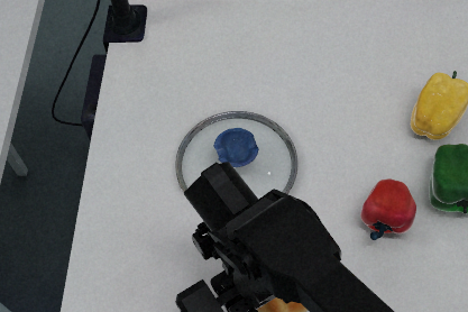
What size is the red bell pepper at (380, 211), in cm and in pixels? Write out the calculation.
Real size ≈ 6.6 cm
Edges: (362, 220), (411, 197)
Apparent size = √((411 - 362)² + (220 - 197)²) = 54 px
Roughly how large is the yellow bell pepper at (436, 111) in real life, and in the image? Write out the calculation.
Real size ≈ 8.6 cm
Edges: (423, 135), (456, 78)
Apparent size = √((456 - 423)² + (135 - 78)²) = 66 px
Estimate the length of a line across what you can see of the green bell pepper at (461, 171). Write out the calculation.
Real size ≈ 8.8 cm
Edges: (461, 143), (461, 211)
Apparent size = 211 - 143 = 68 px
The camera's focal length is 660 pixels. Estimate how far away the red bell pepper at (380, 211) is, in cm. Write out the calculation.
Depth = focal length · real size / apparent size = 660 · 6.6 / 54 = 80.7 cm
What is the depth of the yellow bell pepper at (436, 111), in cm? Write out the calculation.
Depth = focal length · real size / apparent size = 660 · 8.6 / 66 = 86.0 cm
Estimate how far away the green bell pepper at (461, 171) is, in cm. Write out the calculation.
Depth = focal length · real size / apparent size = 660 · 8.8 / 68 = 85.4 cm
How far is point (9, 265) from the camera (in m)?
1.752
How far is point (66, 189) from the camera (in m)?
1.832
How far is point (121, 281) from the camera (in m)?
0.896
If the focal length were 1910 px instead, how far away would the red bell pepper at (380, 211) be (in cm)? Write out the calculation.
Depth = focal length · real size / apparent size = 1910 · 6.6 / 54 = 233.4 cm
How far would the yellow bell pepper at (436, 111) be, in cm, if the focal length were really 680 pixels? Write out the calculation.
Depth = focal length · real size / apparent size = 680 · 8.6 / 66 = 88.6 cm
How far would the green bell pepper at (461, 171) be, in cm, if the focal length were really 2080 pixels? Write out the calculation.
Depth = focal length · real size / apparent size = 2080 · 8.8 / 68 = 269.2 cm
